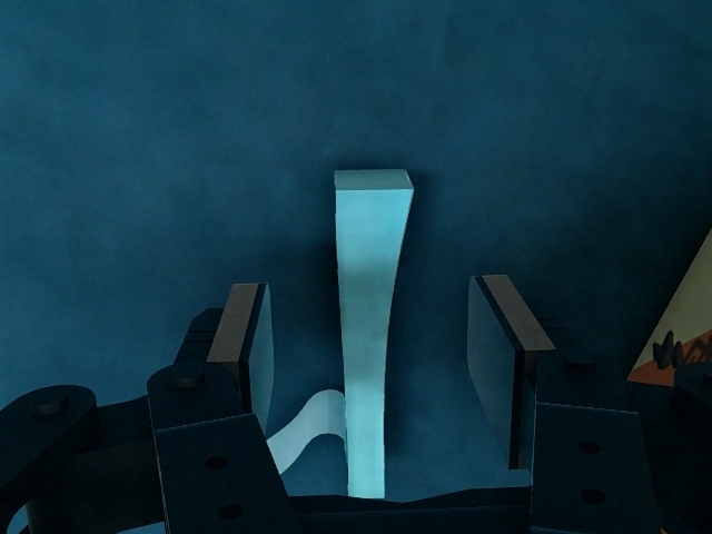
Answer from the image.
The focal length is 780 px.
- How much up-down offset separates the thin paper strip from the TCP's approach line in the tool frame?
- 32 mm down.
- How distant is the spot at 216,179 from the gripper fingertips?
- 54 mm.
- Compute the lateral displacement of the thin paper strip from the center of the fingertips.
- 10 mm to the left.
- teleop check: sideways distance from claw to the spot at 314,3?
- 11 mm to the left.
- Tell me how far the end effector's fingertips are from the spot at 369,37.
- 65 mm.
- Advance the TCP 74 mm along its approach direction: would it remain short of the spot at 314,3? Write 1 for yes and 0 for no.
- 0
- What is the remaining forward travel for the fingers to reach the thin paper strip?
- 26 mm.
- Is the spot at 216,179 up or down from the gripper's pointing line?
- Up.
